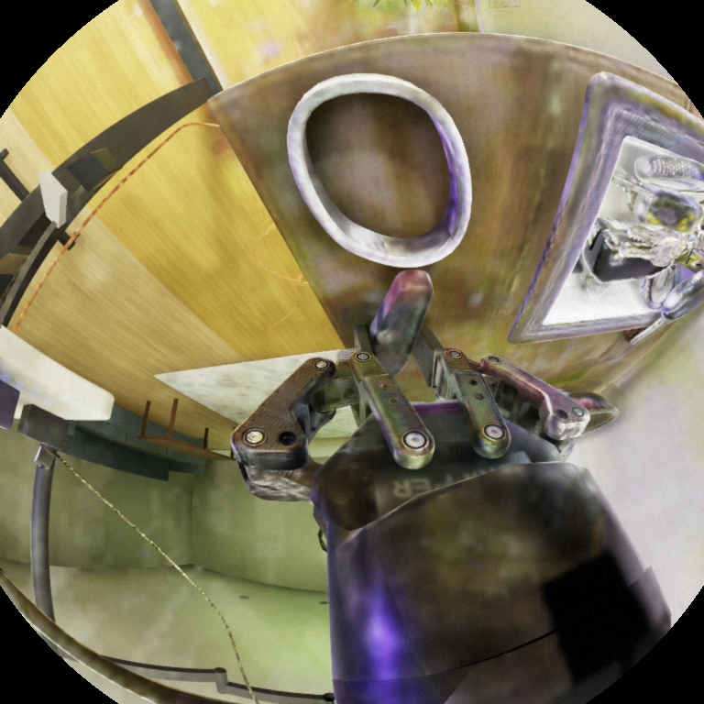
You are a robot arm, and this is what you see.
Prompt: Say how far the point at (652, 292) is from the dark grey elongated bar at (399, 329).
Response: Approx. 16.5 centimetres

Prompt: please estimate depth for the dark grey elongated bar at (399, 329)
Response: Approx. 14.9 centimetres

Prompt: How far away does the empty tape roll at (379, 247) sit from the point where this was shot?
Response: Approx. 10.9 centimetres

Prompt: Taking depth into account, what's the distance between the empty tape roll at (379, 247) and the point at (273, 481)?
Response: Approx. 9.3 centimetres

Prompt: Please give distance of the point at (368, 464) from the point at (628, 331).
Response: Approx. 26.0 centimetres

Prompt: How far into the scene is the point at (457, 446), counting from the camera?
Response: Approx. 8.3 centimetres

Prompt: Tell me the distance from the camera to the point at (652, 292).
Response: Approx. 10.6 centimetres

